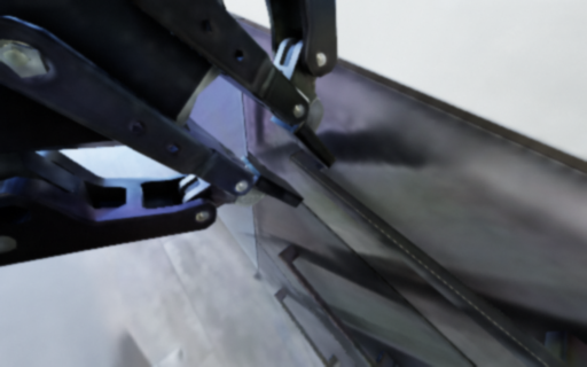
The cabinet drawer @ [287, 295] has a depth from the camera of 21 in.
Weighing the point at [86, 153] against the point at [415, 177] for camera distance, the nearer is the point at [415, 177].
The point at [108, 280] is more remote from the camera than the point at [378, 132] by 24 in.
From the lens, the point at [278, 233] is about 14 in away.
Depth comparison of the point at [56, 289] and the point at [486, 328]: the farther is the point at [56, 289].
